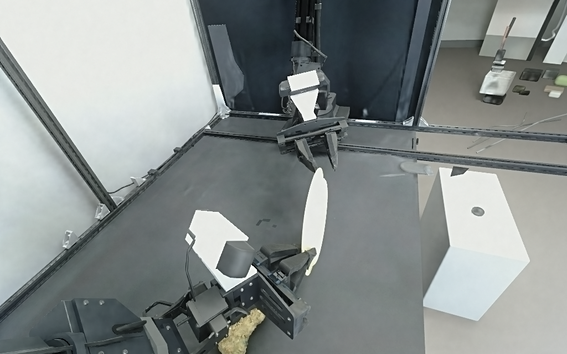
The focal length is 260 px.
Operator: Does the oval plate at [320, 197] appear closer to the camera than the surface at [71, 260] in this picture?
(1) Yes
(2) No
Robot: (1) Yes
Operator: Relative to the camera, is the surface at [215, 109] nearer than the surface at [178, 290]?
(1) Yes
(2) No
Robot: (2) No
Operator: Is the surface at [357, 22] more than 42 cm from where the picture was taken?
(1) Yes
(2) No
Robot: (1) Yes
Operator: How far is the oval plate at [320, 197] to the surface at [178, 290]?
(1) 170.7 cm
(2) 34.3 cm
(3) 100.0 cm
(4) 58.6 cm
Robot: (2) 34.3 cm
Operator: checking depth order, the surface at [328, 317] or the surface at [396, 45] nearer the camera?
(1) the surface at [328, 317]
(2) the surface at [396, 45]
Robot: (1) the surface at [328, 317]
Operator: Tell me the distance between the camera and the surface at [2, 17].
(1) 157.8 cm
(2) 25.7 cm
(3) 47.1 cm
(4) 86.2 cm
Robot: (3) 47.1 cm
